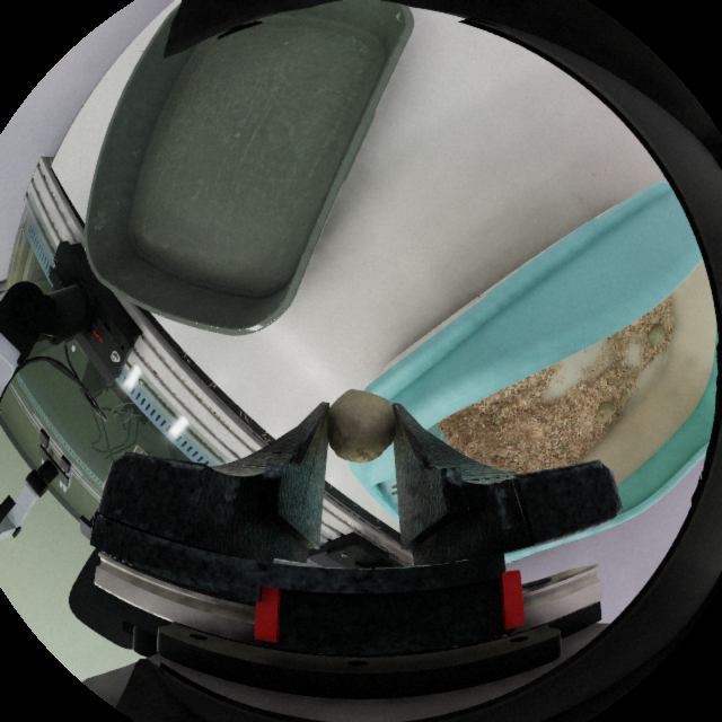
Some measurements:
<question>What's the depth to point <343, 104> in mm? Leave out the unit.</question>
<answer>197</answer>
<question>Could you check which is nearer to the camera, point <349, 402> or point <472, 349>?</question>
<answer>point <349, 402></answer>
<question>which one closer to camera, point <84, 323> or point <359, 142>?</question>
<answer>point <359, 142></answer>
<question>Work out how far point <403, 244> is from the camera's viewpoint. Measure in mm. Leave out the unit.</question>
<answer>254</answer>
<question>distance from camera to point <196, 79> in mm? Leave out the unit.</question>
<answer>175</answer>
